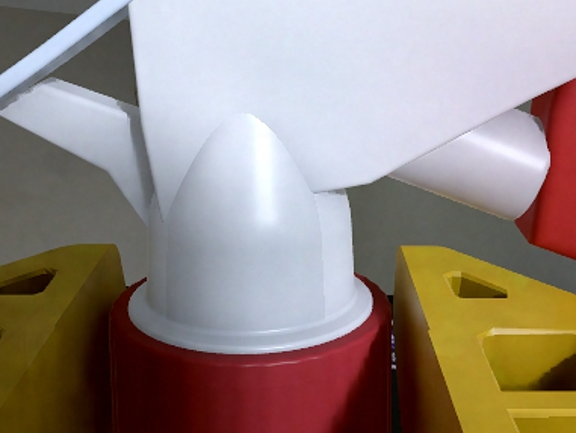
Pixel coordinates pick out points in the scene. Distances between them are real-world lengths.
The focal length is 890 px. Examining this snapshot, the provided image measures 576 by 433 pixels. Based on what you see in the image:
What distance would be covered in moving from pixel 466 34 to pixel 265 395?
3.8 centimetres

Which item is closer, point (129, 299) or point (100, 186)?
point (129, 299)

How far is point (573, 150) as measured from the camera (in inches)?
3.32

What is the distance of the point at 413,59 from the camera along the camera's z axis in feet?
0.264

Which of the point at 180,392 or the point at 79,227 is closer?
the point at 180,392

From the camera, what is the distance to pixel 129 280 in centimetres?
167.1

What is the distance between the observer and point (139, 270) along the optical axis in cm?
169.6

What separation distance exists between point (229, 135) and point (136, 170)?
0.038 ft

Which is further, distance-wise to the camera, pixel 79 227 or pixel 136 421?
pixel 79 227

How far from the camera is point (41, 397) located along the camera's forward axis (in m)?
0.077

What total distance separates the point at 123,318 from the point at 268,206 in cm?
2.0

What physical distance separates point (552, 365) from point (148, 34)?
1.86 inches

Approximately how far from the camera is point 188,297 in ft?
0.279

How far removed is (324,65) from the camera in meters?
0.081

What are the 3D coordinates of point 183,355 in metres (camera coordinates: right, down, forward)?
(-0.010, 0.013, 0.083)

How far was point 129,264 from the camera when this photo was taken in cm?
170.2

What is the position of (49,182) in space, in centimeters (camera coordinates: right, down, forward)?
(-48.4, -6.9, 182.3)

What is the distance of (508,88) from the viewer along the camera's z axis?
0.081 m

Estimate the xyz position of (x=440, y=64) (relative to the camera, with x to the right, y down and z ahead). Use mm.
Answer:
(14, -14, 81)

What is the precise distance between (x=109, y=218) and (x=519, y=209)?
1736 millimetres

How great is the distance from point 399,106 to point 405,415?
0.035m
